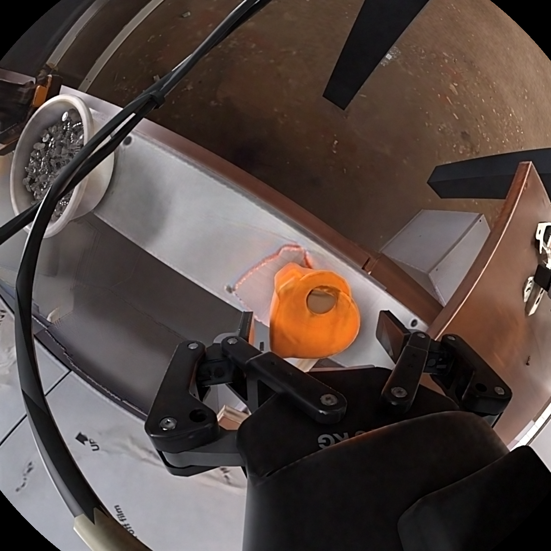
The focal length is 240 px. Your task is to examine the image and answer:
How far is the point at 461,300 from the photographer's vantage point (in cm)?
17.4

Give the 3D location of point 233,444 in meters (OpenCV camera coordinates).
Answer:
(-0.013, 0.054, 0.063)

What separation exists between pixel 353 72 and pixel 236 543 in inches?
41.64

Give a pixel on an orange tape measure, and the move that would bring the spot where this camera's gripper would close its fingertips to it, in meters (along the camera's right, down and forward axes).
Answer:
[318, 304], offset (-0.001, -0.011, -0.018)

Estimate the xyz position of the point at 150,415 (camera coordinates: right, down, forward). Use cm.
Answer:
(-4.0, 4.4, 6.0)

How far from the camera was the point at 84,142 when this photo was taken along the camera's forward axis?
105mm

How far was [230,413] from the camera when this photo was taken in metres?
0.231

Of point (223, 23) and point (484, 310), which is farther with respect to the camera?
point (484, 310)

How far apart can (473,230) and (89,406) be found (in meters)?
0.972

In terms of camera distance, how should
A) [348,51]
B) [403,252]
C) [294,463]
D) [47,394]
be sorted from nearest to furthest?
1. [294,463]
2. [47,394]
3. [348,51]
4. [403,252]

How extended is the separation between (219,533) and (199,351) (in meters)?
0.223

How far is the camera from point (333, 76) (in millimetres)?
638

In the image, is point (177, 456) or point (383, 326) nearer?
point (177, 456)

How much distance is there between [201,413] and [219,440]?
0.011 m

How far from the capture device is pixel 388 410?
65 millimetres

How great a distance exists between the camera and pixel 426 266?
651 millimetres

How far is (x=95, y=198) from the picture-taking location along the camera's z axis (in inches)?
5.89

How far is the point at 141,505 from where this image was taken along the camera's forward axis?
122 mm
